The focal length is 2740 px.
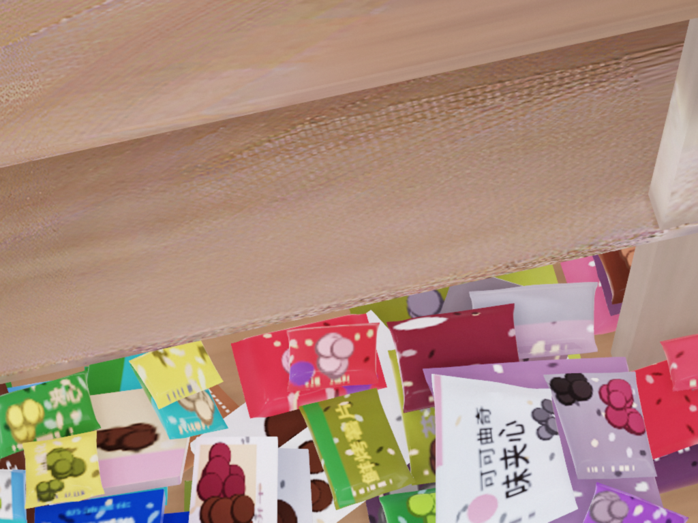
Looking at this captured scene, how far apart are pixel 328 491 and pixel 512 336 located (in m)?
0.216

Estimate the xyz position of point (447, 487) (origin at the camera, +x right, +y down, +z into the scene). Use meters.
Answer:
(0.084, 0.193, 2.335)

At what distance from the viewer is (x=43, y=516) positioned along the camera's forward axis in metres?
2.360

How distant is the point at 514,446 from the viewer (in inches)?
91.70

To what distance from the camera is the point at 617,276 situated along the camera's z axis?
2.498 meters

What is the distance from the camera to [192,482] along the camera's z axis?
93.51 inches

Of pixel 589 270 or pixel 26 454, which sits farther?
pixel 589 270

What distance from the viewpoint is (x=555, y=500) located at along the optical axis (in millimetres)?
2310

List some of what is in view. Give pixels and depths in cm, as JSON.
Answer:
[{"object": "pale purple snack bag", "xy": [612, 417], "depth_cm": 236.3}, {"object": "white snack packet", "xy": [481, 458], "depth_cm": 233.3}, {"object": "yellow snack bag", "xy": [156, 370], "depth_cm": 235.2}, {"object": "green snack bag", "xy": [350, 462], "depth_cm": 241.4}]

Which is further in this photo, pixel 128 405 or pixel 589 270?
pixel 589 270

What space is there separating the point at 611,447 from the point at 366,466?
8.65 inches

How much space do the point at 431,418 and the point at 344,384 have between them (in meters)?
0.085

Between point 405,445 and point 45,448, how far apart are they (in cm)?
33.1

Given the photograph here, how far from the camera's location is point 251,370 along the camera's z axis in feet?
8.079

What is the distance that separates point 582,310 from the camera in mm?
2476

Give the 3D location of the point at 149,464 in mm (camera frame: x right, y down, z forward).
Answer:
(-173, 176, 2377)

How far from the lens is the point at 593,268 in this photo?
8.406 ft
